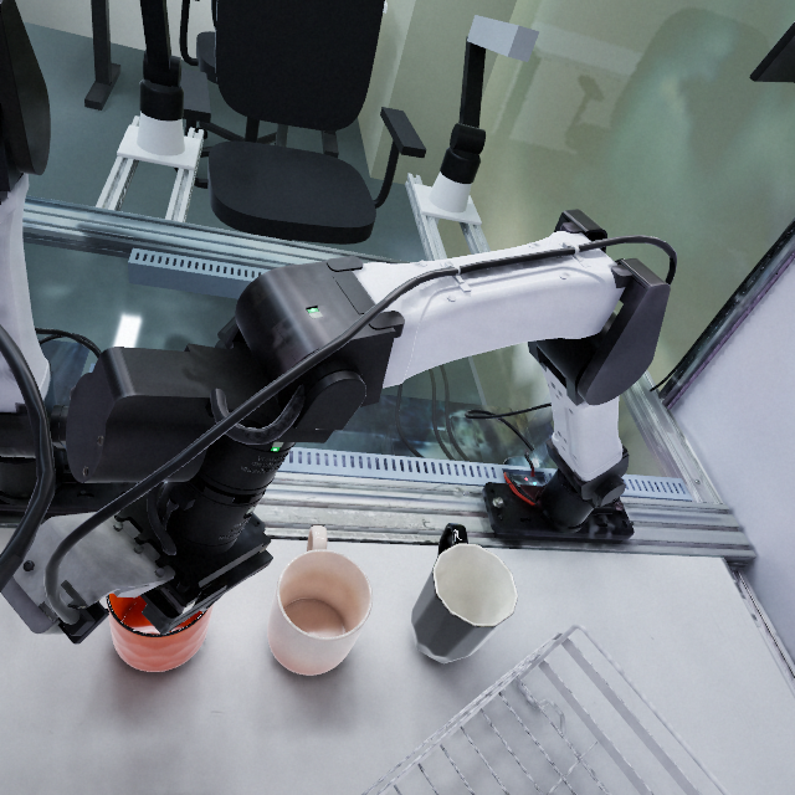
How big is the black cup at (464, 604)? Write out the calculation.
Physical size: about 12.2 cm
Edge pixels: (442, 663), (486, 550)
Apparent size = sqrt((486 - 442)^2 + (663 - 550)^2) = 121 px
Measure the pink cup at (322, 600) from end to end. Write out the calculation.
Physical size: about 11.3 cm
Edge pixels: (280, 663), (350, 559)
Apparent size = sqrt((350 - 280)^2 + (663 - 559)^2) = 125 px
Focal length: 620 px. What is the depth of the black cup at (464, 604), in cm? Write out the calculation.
Depth = focal length * physical size / apparent size = 620 * 12.2 / 121 = 62.5 cm
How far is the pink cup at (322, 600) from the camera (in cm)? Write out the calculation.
Depth = focal length * physical size / apparent size = 620 * 11.3 / 125 = 56.0 cm
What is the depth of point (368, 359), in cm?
33.0
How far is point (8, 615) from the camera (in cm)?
55.8
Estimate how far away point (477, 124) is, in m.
1.30
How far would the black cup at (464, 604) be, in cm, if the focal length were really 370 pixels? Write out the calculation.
Depth = focal length * physical size / apparent size = 370 * 12.2 / 121 = 37.3 cm
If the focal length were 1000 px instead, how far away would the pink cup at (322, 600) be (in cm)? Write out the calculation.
Depth = focal length * physical size / apparent size = 1000 * 11.3 / 125 = 90.4 cm
